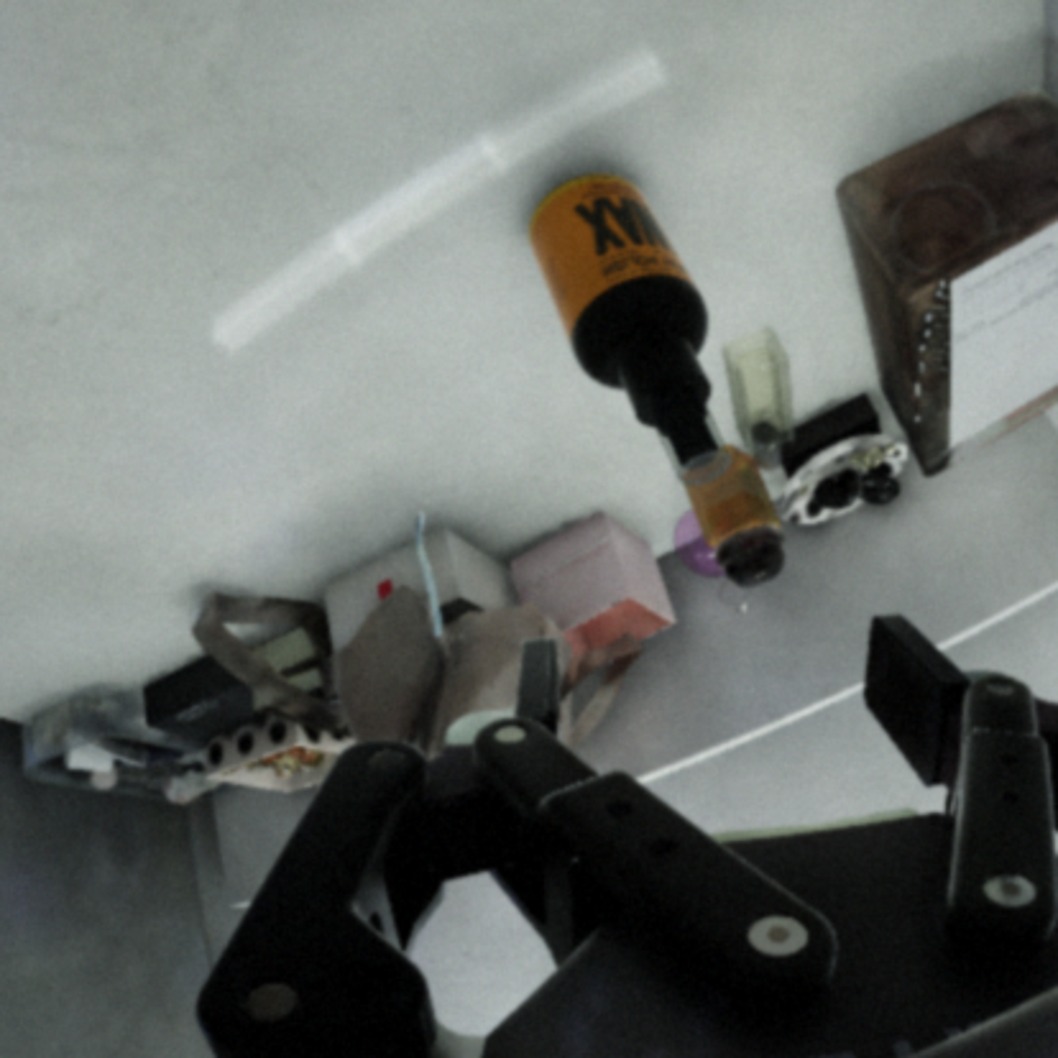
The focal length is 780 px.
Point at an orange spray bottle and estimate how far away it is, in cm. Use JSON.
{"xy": [586, 259], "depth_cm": 25.8}
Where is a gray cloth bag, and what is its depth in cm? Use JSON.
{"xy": [384, 683], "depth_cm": 40.0}
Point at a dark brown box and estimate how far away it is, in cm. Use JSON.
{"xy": [967, 203], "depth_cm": 28.6}
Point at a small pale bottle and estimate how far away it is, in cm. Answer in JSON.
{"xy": [770, 397], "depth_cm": 41.2}
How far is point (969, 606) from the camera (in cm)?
48.8
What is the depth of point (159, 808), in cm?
66.2
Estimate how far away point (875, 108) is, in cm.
28.9
